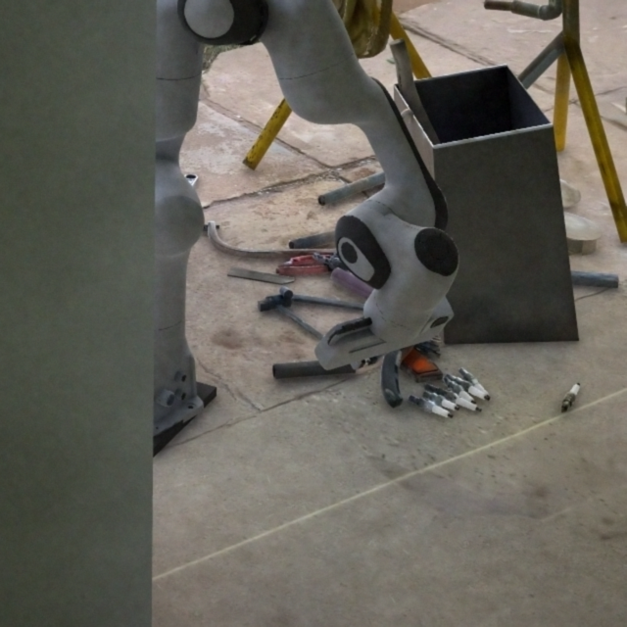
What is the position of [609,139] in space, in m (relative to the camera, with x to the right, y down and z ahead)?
(0.584, -0.342, 3.986)

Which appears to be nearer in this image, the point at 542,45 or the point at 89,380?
the point at 89,380

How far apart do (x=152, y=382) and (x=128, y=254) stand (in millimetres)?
174

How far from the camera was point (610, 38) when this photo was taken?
4.477 meters

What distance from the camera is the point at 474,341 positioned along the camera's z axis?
3.239 m

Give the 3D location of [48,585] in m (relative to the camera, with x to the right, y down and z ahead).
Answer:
(-0.303, 0.311, 2.313)

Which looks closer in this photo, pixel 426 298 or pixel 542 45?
pixel 426 298

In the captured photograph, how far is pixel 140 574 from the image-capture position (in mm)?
2400

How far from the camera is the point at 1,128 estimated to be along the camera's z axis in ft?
6.603

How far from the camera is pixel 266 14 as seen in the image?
8.699 feet

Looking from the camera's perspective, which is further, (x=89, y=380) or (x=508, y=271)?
(x=508, y=271)

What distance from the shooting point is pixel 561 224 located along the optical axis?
3171mm

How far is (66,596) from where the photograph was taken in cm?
233.7

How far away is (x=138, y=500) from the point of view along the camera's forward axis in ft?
7.699

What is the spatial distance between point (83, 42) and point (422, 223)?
890mm

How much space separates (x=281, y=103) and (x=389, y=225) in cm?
103.5

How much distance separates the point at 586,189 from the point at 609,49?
743mm

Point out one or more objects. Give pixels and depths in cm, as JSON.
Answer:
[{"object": "metal pipe stand", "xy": [566, 61], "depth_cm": 364.6}, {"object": "orange reflector", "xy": [423, 371], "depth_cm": 312.8}]
